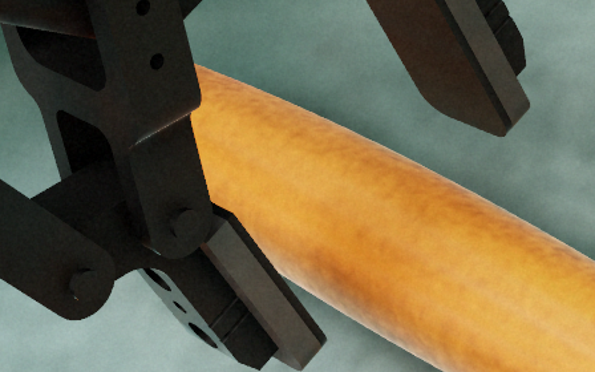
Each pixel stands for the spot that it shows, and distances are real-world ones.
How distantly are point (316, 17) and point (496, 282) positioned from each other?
0.376 feet

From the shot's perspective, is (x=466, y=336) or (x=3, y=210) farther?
(x=466, y=336)

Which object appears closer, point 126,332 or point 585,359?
point 585,359

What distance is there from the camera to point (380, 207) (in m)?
0.371

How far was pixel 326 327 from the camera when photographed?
0.398 metres

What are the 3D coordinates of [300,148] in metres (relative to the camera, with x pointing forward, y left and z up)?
(0.387, -0.001, 0.007)

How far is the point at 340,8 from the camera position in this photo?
45.1cm

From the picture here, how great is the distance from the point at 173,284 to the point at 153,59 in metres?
0.044

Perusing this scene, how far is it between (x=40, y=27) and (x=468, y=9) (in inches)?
3.24

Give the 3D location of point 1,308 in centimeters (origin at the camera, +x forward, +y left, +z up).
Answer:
(43.2, 5.9, -2.4)

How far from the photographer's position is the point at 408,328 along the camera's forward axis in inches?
14.39

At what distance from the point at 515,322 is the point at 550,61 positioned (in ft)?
0.289

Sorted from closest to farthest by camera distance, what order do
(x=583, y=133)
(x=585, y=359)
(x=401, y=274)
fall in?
(x=585, y=359) → (x=401, y=274) → (x=583, y=133)

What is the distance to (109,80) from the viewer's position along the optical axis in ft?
1.037

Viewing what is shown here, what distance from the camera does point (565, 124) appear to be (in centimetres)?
41.1

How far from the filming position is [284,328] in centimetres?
35.7

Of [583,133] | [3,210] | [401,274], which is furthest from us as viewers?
[583,133]

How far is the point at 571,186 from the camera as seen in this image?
0.400 metres

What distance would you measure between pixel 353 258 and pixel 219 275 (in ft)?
0.103

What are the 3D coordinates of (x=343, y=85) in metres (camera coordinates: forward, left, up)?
(0.438, -0.009, 0.020)

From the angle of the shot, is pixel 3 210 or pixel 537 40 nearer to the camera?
pixel 3 210

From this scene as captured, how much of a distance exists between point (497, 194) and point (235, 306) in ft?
0.237

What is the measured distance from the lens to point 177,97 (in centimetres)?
31.9
